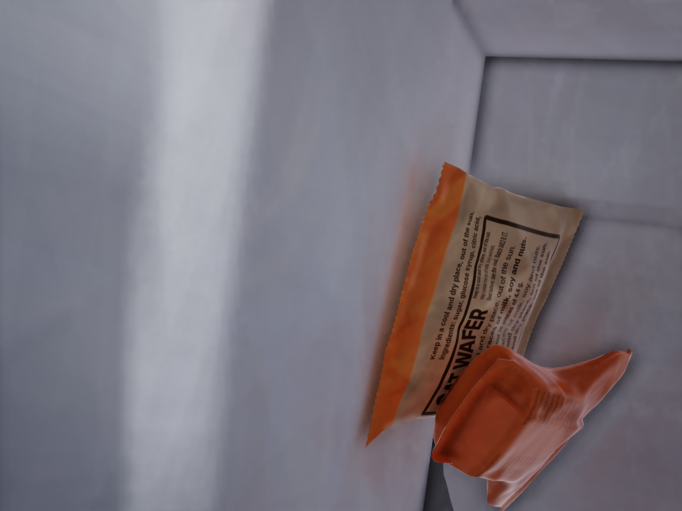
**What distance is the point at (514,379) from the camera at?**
Depth: 173 mm.

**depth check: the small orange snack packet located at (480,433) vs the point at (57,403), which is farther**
The small orange snack packet located at (480,433) is farther.

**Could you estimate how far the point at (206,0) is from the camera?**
It's roughly 93 mm from the lens.

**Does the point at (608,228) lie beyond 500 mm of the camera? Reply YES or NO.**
NO

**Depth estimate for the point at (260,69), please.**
Maybe 108 mm.

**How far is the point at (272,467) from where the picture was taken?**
Around 137 mm.

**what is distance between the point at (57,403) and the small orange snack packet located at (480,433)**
Approximately 123 mm.

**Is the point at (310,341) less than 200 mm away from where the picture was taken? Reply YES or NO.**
YES

